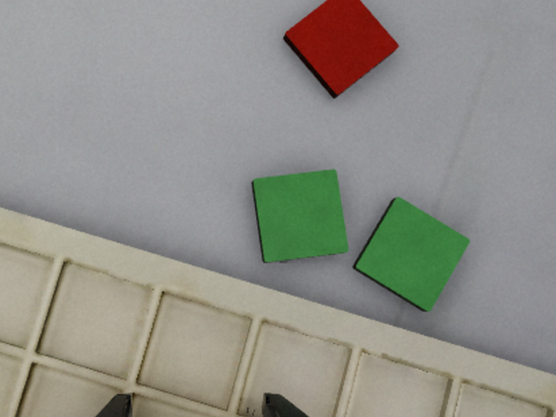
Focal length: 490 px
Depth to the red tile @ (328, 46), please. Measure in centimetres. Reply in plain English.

Roughly 16.0 centimeters.

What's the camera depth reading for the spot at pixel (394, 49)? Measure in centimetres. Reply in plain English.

I'd estimate 16.5 centimeters.

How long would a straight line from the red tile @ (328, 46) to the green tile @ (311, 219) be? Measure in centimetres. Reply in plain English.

Approximately 5.3 centimeters.

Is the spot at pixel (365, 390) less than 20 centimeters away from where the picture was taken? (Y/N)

Y

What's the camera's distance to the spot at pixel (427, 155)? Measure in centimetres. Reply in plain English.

Roughly 16.4 centimeters from the viewpoint.

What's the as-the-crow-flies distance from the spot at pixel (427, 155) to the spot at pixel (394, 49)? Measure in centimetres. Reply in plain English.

They're about 3.3 centimeters apart.

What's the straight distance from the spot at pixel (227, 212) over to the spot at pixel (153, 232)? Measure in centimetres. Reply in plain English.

I'd say 2.3 centimeters.

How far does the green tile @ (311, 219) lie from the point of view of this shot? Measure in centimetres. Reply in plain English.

Roughly 14.8 centimeters.

